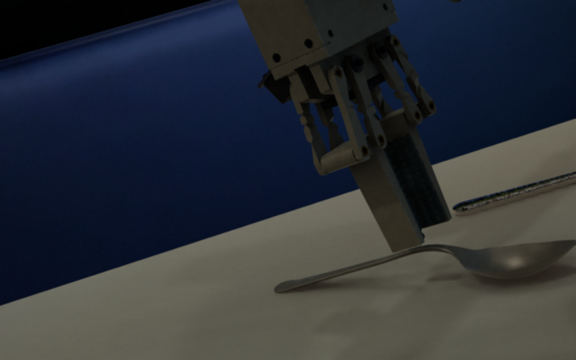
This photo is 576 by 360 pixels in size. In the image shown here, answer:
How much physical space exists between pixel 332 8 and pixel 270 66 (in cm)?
4.5

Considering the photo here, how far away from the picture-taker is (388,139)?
2.163ft

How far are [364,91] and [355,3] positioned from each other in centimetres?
5.0

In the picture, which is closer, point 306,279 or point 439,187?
point 439,187

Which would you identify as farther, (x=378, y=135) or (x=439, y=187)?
(x=439, y=187)

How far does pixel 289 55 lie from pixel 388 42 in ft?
0.239

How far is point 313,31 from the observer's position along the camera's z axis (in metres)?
0.594

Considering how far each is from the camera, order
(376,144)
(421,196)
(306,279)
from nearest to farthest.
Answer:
1. (376,144)
2. (421,196)
3. (306,279)

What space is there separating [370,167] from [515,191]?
18.4cm

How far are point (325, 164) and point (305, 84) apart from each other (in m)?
0.045

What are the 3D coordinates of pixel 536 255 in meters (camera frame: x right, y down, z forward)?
(0.137, 0.042, 0.630)

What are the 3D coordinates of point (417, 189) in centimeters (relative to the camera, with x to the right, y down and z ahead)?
(7.5, 0.5, 65.7)

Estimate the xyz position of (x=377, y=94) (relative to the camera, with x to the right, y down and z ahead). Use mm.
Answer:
(53, -51, 676)

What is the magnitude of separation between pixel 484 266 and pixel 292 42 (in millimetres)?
165

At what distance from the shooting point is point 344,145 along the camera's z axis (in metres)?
0.622

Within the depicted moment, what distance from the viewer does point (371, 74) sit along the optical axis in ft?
2.085

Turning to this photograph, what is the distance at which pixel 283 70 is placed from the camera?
61.3cm

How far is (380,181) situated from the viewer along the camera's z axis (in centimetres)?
62.5

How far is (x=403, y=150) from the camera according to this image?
0.654m

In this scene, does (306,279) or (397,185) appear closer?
(397,185)

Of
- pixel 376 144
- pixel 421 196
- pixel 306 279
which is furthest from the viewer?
pixel 306 279

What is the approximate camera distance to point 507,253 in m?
0.642

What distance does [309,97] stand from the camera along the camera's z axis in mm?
613
